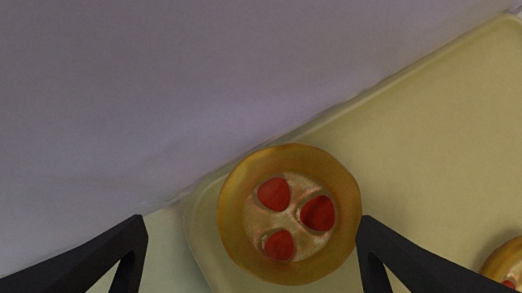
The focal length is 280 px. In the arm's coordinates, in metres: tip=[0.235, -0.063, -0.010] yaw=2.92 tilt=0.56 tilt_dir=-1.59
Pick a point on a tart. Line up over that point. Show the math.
Tart: at (271, 206)
Going straight down, the gripper lands at: (259, 217)
Error right in the image ≈ 0.006 m
Error up in the image ≈ 0.006 m
Image right, in the arm's axes = (cos(yaw), sin(yaw)) = (cos(2.92), sin(2.92)) = (-0.976, 0.220)
Image up, in the arm's axes = (-sin(yaw), cos(yaw)) = (-0.220, -0.976)
Move = error right × image right + error up × image up = 0.006 × (-0.976, 0.220) + 0.006 × (-0.220, -0.976) = (-0.007, -0.005) m
New position = tip + move = (0.235, -0.063) + (-0.007, -0.005) = (0.228, -0.068) m
Length of the move = √((-0.007)² + (-0.005)²) = 0.009 m
Lined up before the move (within 0.02 m)? 0.009 < 0.02, so yes
